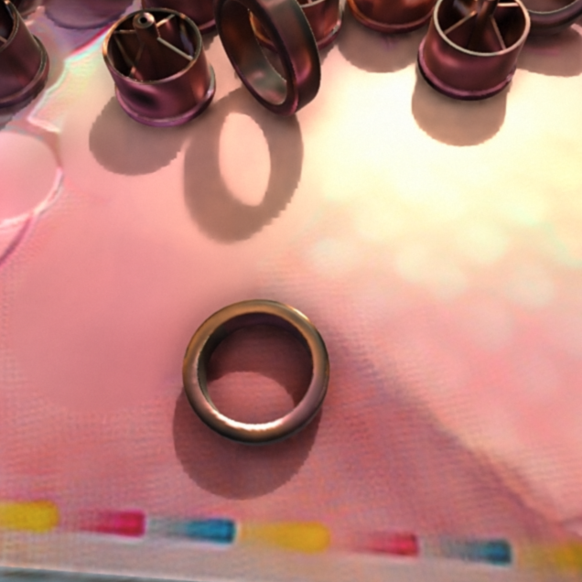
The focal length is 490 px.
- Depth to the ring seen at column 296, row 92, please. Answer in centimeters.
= 11.9
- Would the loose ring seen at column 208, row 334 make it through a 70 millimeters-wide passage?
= Yes
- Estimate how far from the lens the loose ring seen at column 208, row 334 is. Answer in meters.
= 0.109
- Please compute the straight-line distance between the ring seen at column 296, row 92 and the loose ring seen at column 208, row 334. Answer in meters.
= 0.063
